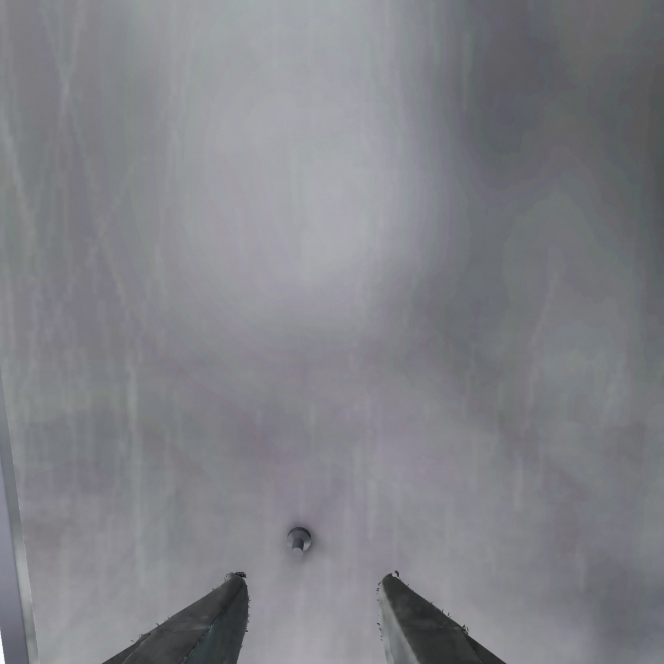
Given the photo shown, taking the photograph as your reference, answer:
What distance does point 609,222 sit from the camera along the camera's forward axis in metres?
0.132

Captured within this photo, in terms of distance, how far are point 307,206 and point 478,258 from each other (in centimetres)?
5.6

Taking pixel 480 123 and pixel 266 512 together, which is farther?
pixel 266 512

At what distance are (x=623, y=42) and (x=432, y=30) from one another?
0.056 m

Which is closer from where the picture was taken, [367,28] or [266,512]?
[367,28]

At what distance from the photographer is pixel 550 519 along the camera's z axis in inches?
5.86

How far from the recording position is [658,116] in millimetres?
127

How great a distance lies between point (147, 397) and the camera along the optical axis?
0.144m

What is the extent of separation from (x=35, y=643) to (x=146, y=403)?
106 millimetres

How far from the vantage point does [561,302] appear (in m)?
0.137

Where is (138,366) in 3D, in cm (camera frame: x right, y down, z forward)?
(-6.4, 1.1, 14.3)

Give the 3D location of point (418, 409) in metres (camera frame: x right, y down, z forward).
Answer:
(0.029, 0.026, 0.143)

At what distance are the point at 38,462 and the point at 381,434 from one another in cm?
11.8

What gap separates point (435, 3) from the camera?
12.3cm

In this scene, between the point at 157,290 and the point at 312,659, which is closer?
the point at 157,290

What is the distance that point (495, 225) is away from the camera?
0.133 m

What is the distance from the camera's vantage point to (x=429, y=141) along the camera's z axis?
129mm
